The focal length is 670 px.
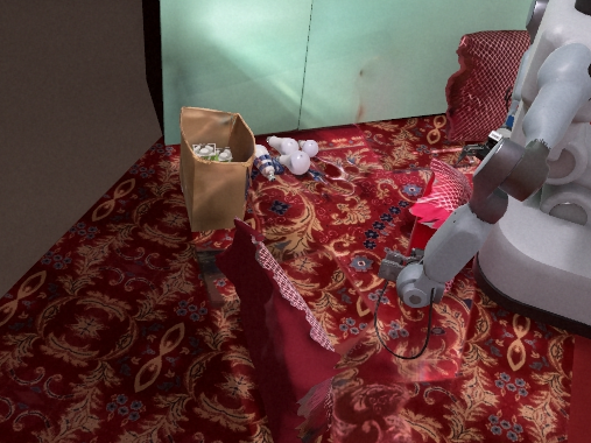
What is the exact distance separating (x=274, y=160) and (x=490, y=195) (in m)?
1.088

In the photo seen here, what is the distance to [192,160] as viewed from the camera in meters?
1.911

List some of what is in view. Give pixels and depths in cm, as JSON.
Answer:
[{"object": "large round white bulb", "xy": [294, 160], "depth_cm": 225.3}, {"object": "medium white bulb", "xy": [283, 143], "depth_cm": 232.9}, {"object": "red cushion", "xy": [289, 352], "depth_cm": 133.7}, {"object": "brown cardboard box", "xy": [212, 210], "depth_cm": 200.5}]

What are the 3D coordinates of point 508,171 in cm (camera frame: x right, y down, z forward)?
(40.3, -9.4, 125.8)

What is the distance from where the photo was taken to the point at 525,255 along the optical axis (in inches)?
69.15

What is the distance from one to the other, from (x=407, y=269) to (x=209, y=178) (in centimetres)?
70.1

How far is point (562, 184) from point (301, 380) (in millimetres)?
988

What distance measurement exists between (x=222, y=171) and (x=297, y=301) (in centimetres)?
62.6

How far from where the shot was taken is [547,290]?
177.1cm

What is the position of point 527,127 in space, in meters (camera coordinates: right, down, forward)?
(0.472, -0.191, 1.355)

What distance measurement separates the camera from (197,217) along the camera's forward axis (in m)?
2.011

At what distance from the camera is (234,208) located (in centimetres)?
202.0

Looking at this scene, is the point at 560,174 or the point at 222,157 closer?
the point at 560,174

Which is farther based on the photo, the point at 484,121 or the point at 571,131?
the point at 484,121

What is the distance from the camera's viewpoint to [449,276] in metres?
1.418

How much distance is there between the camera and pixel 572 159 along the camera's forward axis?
1.723 metres

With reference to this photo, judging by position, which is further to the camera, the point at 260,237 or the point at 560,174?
the point at 560,174

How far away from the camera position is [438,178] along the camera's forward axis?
71.59 inches
